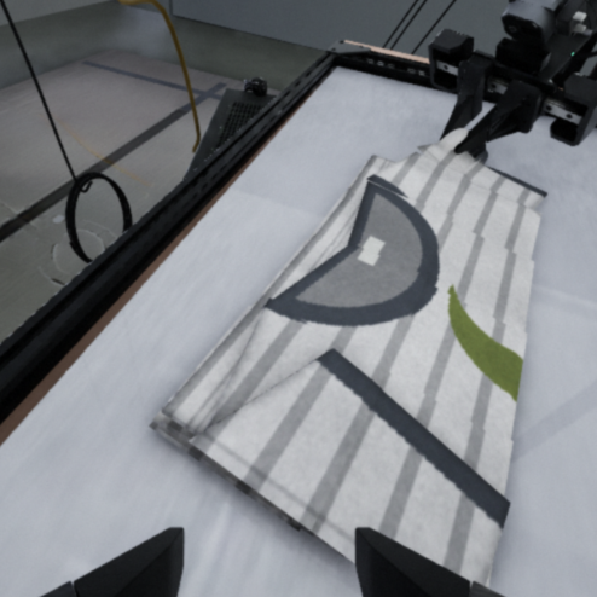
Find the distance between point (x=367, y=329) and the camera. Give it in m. ~0.223 metres
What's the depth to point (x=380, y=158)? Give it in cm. ~38.8 centimetres
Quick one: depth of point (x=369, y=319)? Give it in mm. ~228 millimetres
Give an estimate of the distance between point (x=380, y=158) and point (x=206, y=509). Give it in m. ~0.340 metres
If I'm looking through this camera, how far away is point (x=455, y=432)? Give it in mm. ~194 millimetres
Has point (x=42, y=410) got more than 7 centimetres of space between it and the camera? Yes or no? Yes
